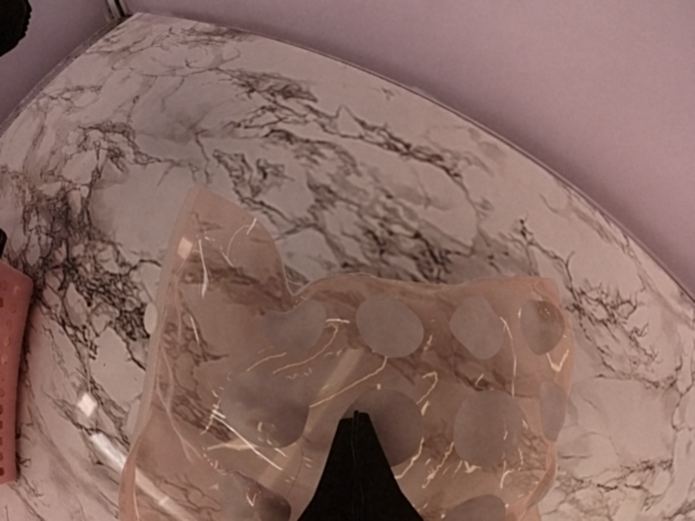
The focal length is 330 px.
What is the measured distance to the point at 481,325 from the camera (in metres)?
0.125

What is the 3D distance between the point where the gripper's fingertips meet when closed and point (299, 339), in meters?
0.042

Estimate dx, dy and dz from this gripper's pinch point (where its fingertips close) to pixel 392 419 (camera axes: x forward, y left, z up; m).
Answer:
(0.013, -0.015, -0.004)

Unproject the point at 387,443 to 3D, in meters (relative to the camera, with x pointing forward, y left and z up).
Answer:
(0.099, -0.014, -0.063)

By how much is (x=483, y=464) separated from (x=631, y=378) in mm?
220

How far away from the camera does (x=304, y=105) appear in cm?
26.5

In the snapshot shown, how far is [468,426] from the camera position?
0.103 meters

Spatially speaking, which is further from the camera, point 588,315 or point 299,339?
point 588,315

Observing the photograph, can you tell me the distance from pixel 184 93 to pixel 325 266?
0.236 metres

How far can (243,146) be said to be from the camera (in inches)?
9.70

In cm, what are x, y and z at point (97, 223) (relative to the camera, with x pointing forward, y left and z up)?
(21.7, 21.2, 3.1)

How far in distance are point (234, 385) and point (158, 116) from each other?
11.29 inches

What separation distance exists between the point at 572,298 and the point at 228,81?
0.368 meters

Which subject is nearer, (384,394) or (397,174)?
(384,394)

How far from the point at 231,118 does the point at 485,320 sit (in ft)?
0.841

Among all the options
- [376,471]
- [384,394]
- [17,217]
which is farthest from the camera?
[17,217]

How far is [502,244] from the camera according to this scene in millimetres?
226

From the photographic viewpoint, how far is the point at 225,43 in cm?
30.2

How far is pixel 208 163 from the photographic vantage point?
24.0 centimetres

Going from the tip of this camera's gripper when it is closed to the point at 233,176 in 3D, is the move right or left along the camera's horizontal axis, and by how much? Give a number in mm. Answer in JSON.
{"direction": "left", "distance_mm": 88}

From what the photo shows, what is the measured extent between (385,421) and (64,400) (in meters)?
0.245

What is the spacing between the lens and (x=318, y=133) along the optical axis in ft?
0.831

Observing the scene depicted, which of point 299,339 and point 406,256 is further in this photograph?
point 406,256

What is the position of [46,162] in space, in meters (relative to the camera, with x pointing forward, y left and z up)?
(0.240, 0.336, 0.110)

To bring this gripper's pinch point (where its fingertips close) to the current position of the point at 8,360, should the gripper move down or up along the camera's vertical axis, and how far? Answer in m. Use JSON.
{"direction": "down", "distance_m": 0.032}

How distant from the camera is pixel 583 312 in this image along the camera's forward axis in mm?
210

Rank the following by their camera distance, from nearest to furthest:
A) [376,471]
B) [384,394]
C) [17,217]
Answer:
1. [376,471]
2. [384,394]
3. [17,217]
